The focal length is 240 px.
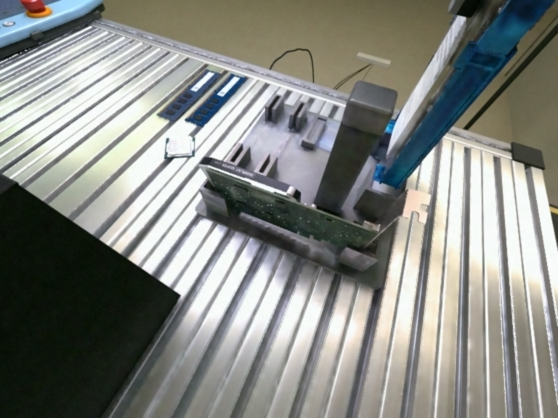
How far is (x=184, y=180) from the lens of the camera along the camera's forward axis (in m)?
0.290

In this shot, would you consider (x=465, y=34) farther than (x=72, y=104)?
No

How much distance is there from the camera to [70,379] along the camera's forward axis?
0.130 m

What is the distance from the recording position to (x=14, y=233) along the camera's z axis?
78 mm

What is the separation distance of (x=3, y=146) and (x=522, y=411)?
60.1 cm

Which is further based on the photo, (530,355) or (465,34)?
(530,355)

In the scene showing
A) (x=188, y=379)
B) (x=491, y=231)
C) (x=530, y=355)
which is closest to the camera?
(x=188, y=379)

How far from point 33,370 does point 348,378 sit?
20.1 cm

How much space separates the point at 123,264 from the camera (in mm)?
132

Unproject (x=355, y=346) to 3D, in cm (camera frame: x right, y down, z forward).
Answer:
(6.7, 12.0, 20.8)

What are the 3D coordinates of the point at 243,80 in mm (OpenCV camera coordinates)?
(-59, -213, 395)

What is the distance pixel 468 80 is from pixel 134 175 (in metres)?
0.327

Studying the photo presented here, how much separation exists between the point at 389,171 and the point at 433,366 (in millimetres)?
174

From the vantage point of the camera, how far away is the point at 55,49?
415 millimetres

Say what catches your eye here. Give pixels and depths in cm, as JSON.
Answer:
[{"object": "graphics card", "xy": [242, 183], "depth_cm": 19.1}, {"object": "silver cpu chip", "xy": [174, 147], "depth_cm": 30.7}, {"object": "ram stick", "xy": [217, 99], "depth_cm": 36.7}]

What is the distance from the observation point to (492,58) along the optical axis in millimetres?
135

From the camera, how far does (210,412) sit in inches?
7.09

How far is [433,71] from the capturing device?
19.6cm
